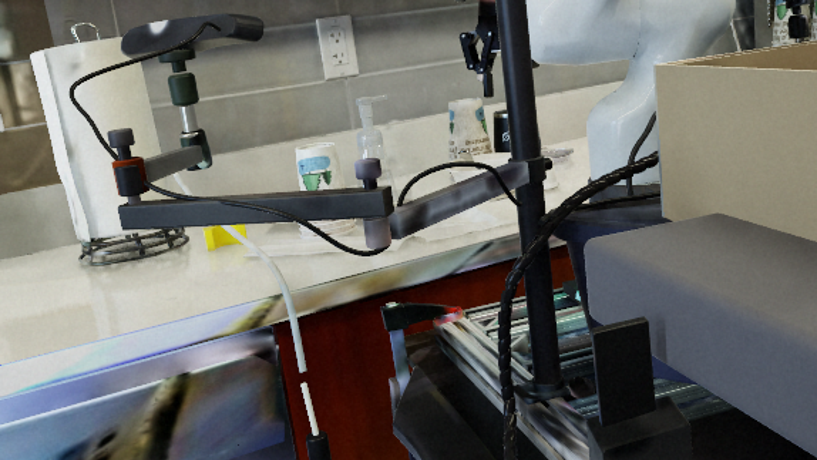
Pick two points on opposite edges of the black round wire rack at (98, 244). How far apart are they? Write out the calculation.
Physical span ≈ 16.0 cm
Opposite edges: (81, 254), (189, 239)
Span in the image = sqrt((189 - 81)^2 + (254 - 239)^2) = 109 px
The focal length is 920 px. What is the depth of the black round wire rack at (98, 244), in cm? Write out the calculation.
Depth = focal length * physical span / span in the image = 920 * 16.0 / 109 = 135.0 cm
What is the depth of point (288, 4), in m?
1.687
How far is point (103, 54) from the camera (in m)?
1.313
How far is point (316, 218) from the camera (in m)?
0.669
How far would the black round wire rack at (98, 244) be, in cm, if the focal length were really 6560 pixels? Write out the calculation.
Depth = focal length * physical span / span in the image = 6560 * 16.0 / 109 = 962.9 cm
